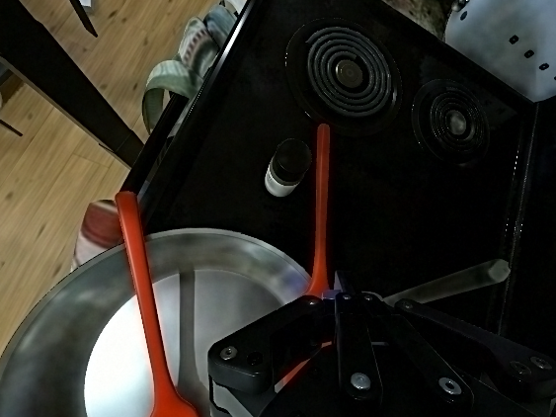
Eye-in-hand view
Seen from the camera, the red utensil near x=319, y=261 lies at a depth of 0.259m.
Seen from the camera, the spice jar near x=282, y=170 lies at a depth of 0.248m.
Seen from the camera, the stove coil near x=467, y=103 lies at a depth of 0.418m.
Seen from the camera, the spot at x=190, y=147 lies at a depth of 0.326m.
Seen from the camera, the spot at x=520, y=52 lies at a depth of 0.415m.
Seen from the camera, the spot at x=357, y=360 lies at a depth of 0.068m.
